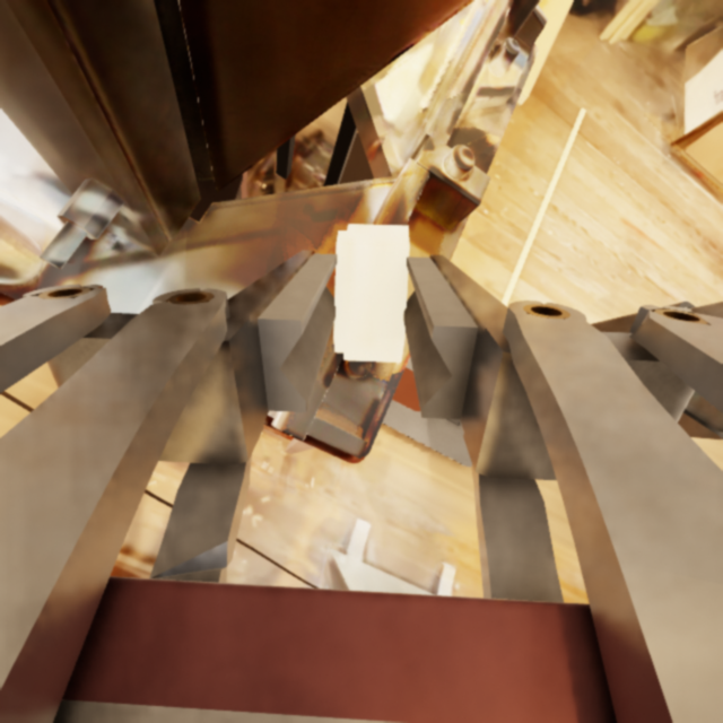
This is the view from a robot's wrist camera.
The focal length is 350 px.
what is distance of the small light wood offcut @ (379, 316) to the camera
That's 116 millimetres.
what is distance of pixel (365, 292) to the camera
That's 115 millimetres.
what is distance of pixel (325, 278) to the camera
That's 89 millimetres.
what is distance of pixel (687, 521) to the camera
That's 18 millimetres.
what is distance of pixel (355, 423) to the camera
That's 182 millimetres.
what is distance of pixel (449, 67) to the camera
That's 242 millimetres.
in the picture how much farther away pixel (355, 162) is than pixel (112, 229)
1088 millimetres more distance.
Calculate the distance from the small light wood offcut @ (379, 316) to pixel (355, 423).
Estimated: 81 millimetres.
